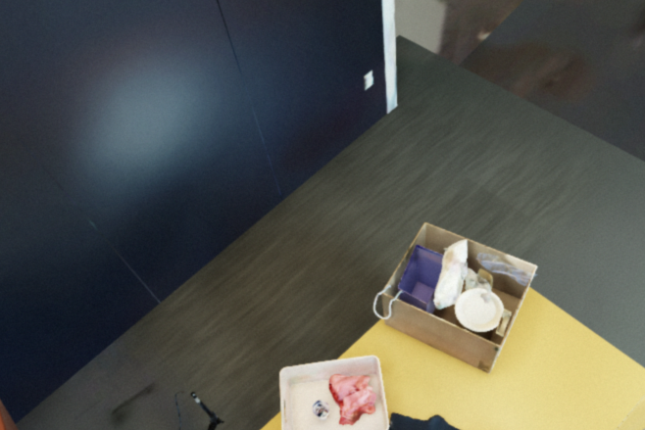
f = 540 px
Query: Quick check: width of the white plate located at <489, 318>?
Result: 0.17 meters.
